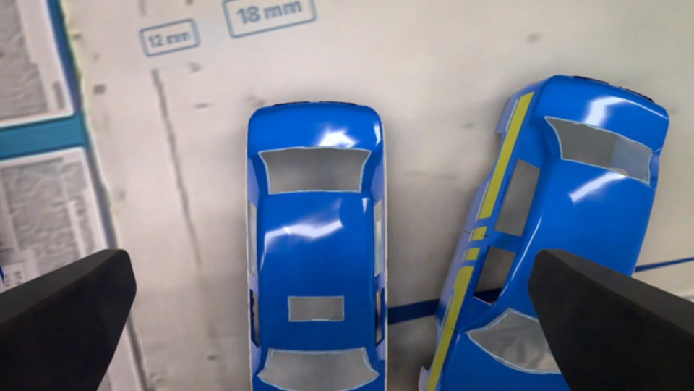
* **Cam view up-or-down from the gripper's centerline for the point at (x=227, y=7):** Up
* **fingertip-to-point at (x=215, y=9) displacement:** Left by 2 in; up by 2 in; forward by 4 in
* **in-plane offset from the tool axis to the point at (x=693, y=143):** Right by 5 in; up by 0 in
